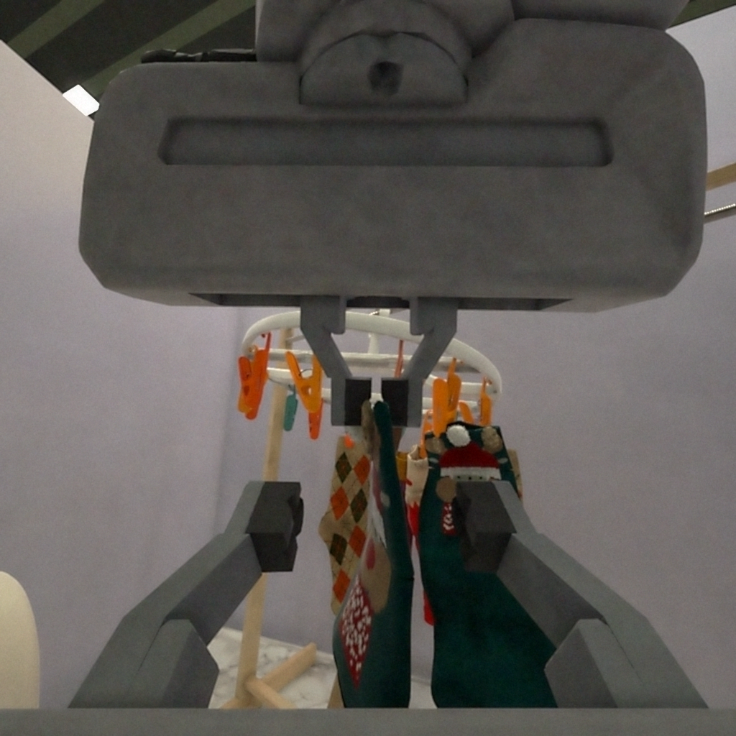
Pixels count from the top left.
When you look at this photo, can you tell me which of the two, the white oval hanger near (x=250, y=369) or the surface at (x=249, y=82), is positioned farther away from the camera that took it?
(a) the surface at (x=249, y=82)
(b) the white oval hanger near (x=250, y=369)

b

What is the depth separation between the surface at (x=422, y=115) and the wooden stand near (x=260, y=693), the farther of the two?
(a) 136 millimeters
(b) 63 millimeters
(c) 291 millimeters
(d) 624 millimeters

c

Is the surface at (x=131, y=264) set back farther from the camera than the surface at (x=704, y=351)?
(a) No
(b) Yes

a

From the camera, how far is the surface at (x=247, y=218)?
(a) 34 millimeters
(b) 91 millimeters
(c) 56 millimeters

b

Using depth, how far is the wooden stand near (x=260, y=693) from the white oval hanger near (x=250, y=369)?
(a) 808 millimeters
(b) 238 millimeters
(c) 439 millimeters
(d) 1490 millimeters

c

